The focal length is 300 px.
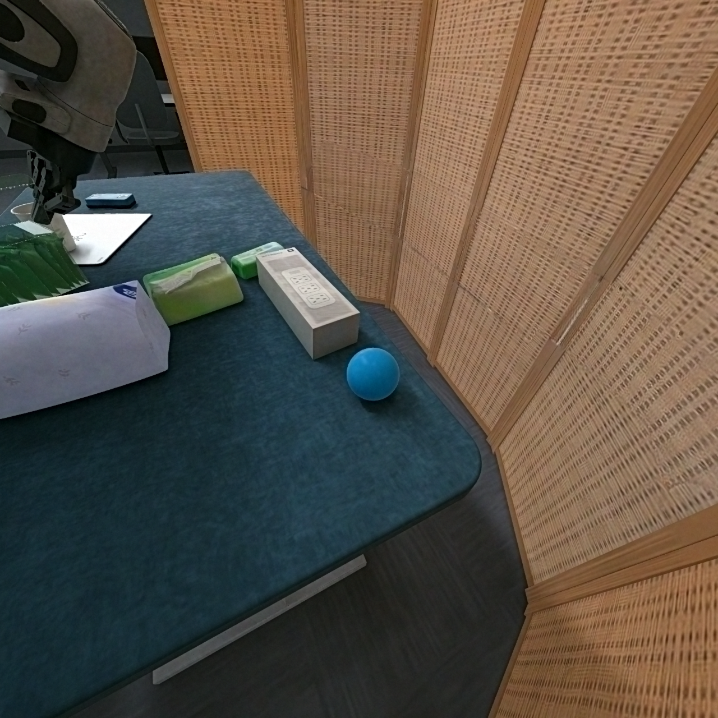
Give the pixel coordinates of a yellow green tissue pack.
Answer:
(211, 290)

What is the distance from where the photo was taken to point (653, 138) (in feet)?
1.839

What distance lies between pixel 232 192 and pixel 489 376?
3.650ft

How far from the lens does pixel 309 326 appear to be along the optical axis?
41.7 centimetres

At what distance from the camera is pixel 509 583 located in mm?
889

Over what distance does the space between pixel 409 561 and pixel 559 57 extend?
4.436ft

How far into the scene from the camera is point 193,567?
0.261m

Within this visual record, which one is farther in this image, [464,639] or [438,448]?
[464,639]

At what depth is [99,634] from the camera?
22.9 centimetres

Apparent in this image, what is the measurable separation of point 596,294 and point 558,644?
75.1cm

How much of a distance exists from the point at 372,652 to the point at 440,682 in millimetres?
175

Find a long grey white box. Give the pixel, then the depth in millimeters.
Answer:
(290, 281), 494 millimeters

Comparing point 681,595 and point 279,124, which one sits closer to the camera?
point 681,595

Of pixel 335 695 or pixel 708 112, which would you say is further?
pixel 335 695

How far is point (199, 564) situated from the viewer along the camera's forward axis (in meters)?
0.263

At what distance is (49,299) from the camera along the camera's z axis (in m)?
0.356

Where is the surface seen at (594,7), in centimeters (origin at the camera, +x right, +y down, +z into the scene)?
(47.0, -70.2, 60.2)

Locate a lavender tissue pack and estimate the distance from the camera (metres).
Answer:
(93, 358), 0.347 metres

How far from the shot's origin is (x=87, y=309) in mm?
346

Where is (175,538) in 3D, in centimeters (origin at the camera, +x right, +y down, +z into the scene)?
(-16.8, 16.4, 27.7)
